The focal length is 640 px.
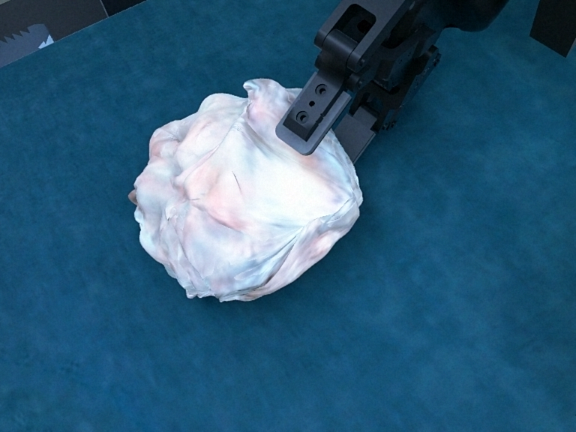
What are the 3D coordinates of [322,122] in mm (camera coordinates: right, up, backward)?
(17, 46, -317)

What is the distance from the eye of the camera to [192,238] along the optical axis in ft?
1.12

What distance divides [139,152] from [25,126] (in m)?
0.09

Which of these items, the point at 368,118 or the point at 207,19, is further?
the point at 207,19

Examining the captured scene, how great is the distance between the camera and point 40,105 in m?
0.46

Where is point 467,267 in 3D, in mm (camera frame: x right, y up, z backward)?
(113, -32, -403)

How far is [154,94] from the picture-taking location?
1.500ft

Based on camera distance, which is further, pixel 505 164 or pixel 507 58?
pixel 507 58

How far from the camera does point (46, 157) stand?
44.2cm

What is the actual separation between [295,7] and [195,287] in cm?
23.7

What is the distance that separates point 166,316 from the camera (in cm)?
39.9

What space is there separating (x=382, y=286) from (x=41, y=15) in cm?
101.5

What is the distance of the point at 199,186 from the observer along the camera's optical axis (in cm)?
33.9

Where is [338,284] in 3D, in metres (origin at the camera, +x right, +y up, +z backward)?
(0.032, -0.043, -0.402)

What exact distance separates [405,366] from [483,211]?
0.375 feet

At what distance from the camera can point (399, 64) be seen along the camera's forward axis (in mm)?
330

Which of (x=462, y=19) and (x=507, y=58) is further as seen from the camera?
(x=507, y=58)

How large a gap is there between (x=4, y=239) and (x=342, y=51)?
263 mm

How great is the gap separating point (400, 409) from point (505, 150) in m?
0.19

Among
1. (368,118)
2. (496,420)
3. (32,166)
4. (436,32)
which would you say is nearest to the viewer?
(436,32)

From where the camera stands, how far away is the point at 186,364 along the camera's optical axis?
38.8 centimetres

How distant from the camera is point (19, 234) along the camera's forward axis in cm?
42.2

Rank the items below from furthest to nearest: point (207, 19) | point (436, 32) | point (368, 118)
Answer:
point (207, 19) → point (368, 118) → point (436, 32)
